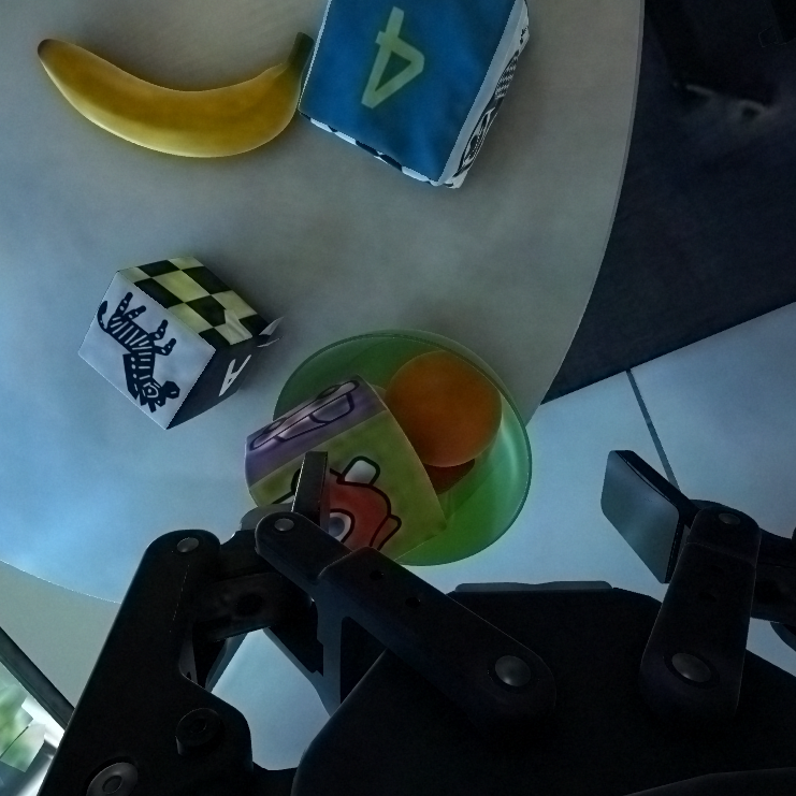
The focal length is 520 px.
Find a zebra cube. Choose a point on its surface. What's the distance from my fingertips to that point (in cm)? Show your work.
Where the fingertips would meet: pixel (460, 462), depth: about 17.4 cm
Zebra cube: pixel (168, 328), depth: about 31.2 cm
Forward = object depth - fingertip depth = 31.2 - 17.4 = 13.8 cm
Right of the fingertips: about -15.6 cm
Down from the fingertips: about -6.0 cm
Distance = sqrt(forward^2 + right^2 + down^2) = sqrt(13.8^2 + (-15.6)^2 + (-6.0)^2) = 21.7 cm
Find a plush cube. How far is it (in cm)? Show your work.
Pixel: (390, 5)
Opposite edges: (323, 18), (504, 95)
Size in the image = sqrt((504 - 323)^2 + (95 - 18)^2) = 197 px
True size: about 8.6 cm
Depth = focal length * true size / size in the image = 520 * 8.6 / 197 = 22.7 cm
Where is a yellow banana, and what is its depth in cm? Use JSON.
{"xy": [225, 118], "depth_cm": 29.6}
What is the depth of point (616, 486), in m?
0.156
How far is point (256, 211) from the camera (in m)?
0.353
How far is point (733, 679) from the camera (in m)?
0.071
